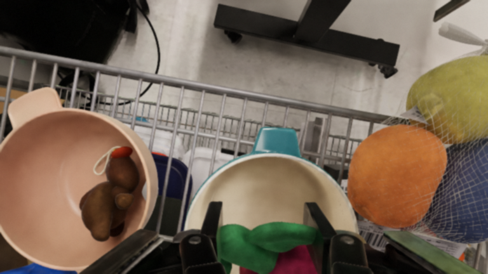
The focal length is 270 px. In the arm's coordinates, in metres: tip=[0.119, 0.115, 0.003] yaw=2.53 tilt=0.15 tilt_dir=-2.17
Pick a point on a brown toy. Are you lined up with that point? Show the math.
Brown toy: pixel (112, 214)
Where the gripper would land: (255, 184)
Offset right in the picture ≈ -0.108 m
Offset up in the picture ≈ -0.012 m
Picture right, in the arm's axes = (cos(yaw), sin(yaw)) = (cos(2.53), sin(2.53)) = (-0.819, 0.574)
Picture up, in the arm's axes = (-sin(yaw), cos(yaw)) = (-0.574, -0.819)
Move = offset right × picture right + offset up × picture up = -0.108 × (-0.819, 0.574) + (-0.012) × (-0.574, -0.819) = (0.095, -0.052) m
New position = tip + move = (0.119, 0.115) + (0.095, -0.052) = (0.214, 0.063) m
Distance to move = √(0.095² + (-0.052)²) = 0.108 m
Lined up (within 0.02 m)? 0.108 ≥ 0.02, so no
